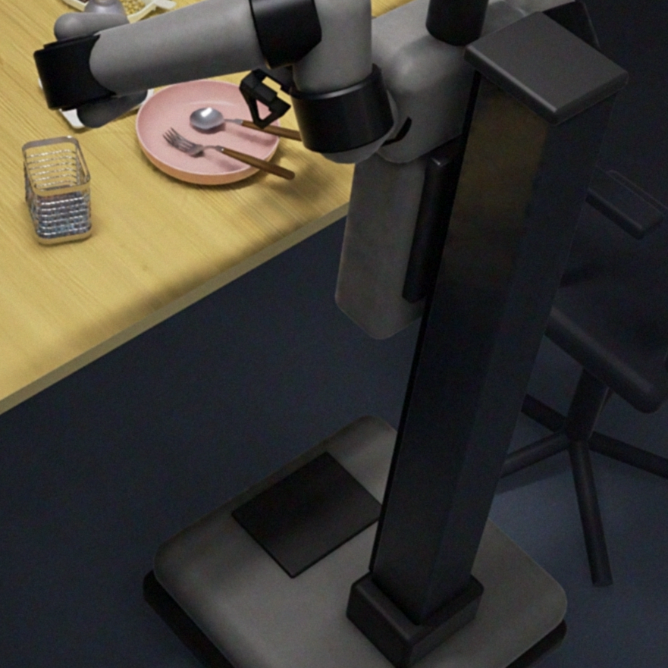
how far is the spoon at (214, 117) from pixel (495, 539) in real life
0.79 m
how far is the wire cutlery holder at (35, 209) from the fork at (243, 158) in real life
0.30 m
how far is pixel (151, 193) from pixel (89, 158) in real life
0.11 m
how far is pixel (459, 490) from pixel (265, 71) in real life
0.58 m
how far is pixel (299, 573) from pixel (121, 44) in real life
1.03 m
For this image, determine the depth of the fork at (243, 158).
2.02 m
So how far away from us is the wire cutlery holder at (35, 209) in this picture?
1.90 m
